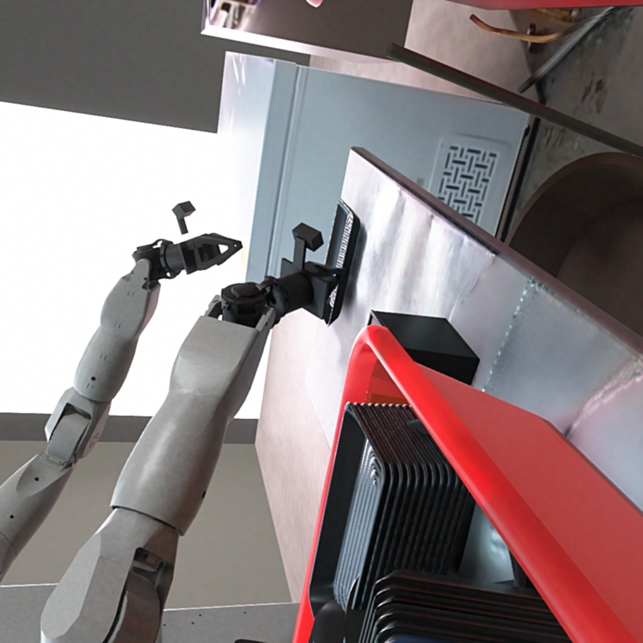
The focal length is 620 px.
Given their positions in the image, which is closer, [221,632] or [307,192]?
[221,632]

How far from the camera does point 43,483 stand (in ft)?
4.20

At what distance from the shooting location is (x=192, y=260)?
47.82 inches

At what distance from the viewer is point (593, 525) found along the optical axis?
13.69 inches

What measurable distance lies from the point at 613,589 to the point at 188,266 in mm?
1021

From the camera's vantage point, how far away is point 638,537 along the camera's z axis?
36.2 cm

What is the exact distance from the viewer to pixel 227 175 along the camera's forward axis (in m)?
2.50

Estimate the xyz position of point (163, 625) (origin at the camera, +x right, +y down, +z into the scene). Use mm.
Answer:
(-256, 492, 1000)

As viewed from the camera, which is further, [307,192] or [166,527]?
[307,192]

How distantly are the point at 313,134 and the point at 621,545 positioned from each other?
1.53 meters

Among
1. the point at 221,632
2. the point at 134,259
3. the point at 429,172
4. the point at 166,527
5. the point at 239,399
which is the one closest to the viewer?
the point at 166,527

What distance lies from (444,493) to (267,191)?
1424 mm

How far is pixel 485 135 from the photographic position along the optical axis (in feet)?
6.00

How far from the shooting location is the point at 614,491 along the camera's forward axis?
0.42m

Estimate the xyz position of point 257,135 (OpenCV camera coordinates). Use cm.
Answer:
(-18.5, -53.9, 179.3)

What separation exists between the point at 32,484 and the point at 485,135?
1.50 meters

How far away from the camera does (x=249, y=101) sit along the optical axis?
2015 millimetres

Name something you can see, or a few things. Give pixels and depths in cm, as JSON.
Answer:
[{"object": "black rectangular tray", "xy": [338, 255], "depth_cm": 111.7}, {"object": "large black tray", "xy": [414, 579], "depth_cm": 32.5}]
